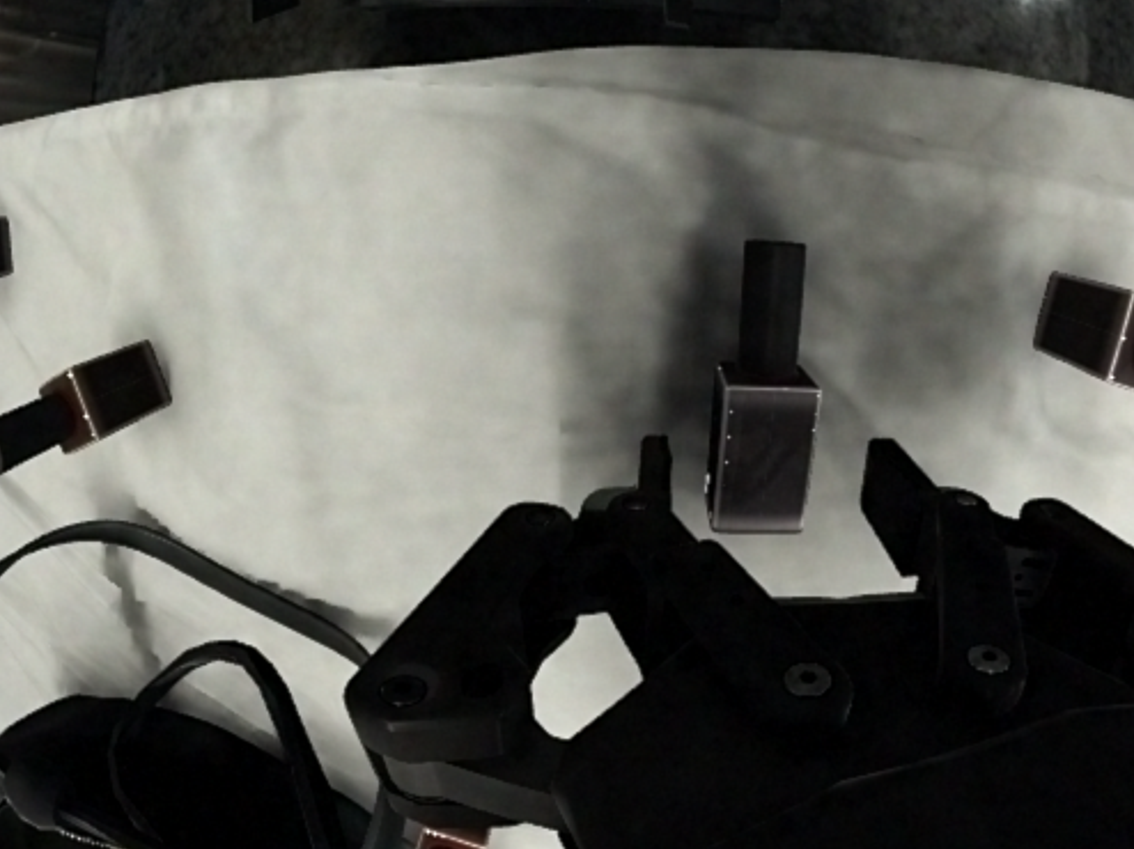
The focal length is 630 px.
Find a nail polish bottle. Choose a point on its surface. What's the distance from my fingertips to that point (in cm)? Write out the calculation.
Where the fingertips would meet: at (766, 464), depth ≈ 16.7 cm
Nail polish bottle: at (751, 496), depth ≈ 16.6 cm
Ahead = object depth - fingertip depth = 16.6 - 16.7 = -0.1 cm
Right of the fingertips ≈ -0.4 cm
Down from the fingertips ≈ 0.9 cm
Distance = √(ahead² + right² + down²) = √((-0.1)² + (-0.4)² + 0.9²) = 1.0 cm
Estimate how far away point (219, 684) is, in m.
0.229
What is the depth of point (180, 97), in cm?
15.9
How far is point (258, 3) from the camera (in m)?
0.258
